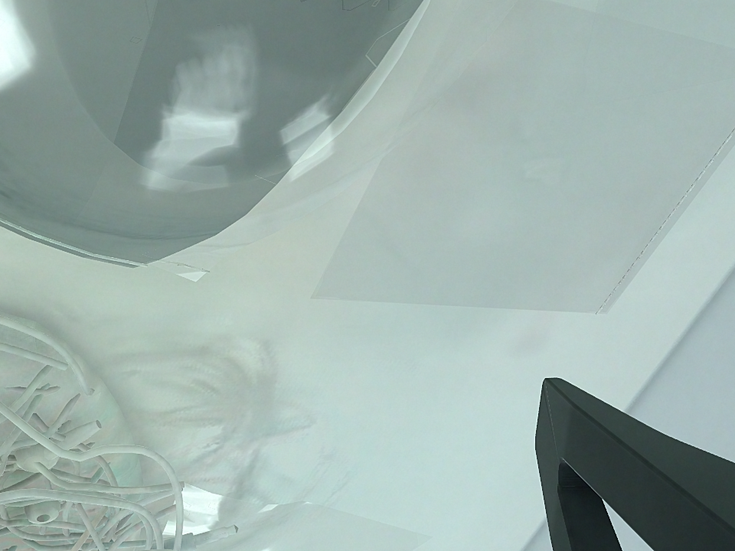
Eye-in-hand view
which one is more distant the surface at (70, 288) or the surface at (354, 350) the surface at (354, 350)
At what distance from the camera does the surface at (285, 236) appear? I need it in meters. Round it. 0.25 meters
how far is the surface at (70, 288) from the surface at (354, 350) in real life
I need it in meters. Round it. 0.10 meters
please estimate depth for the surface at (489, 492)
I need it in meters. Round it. 0.40 meters
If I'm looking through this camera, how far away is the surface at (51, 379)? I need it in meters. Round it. 0.24 meters
